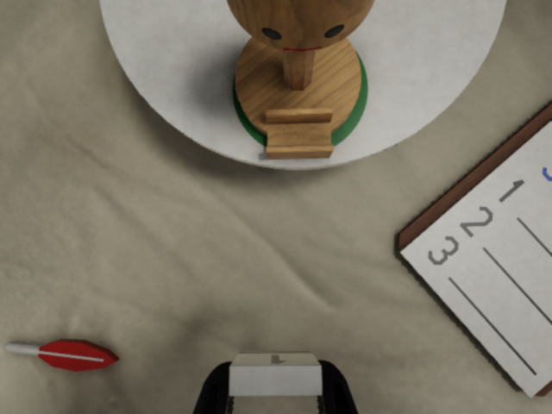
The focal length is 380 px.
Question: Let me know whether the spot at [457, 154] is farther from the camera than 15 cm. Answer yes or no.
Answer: yes

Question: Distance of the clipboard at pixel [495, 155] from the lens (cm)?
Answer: In camera coordinates, the clipboard at pixel [495, 155] has a depth of 23.2 cm.

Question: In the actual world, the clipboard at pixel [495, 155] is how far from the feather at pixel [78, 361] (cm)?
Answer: The vector from the clipboard at pixel [495, 155] to the feather at pixel [78, 361] has a length of 28.6 cm.

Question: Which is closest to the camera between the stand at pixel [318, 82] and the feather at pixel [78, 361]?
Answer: Of the feather at pixel [78, 361] and the stand at pixel [318, 82], the one nearer the lens is the stand.

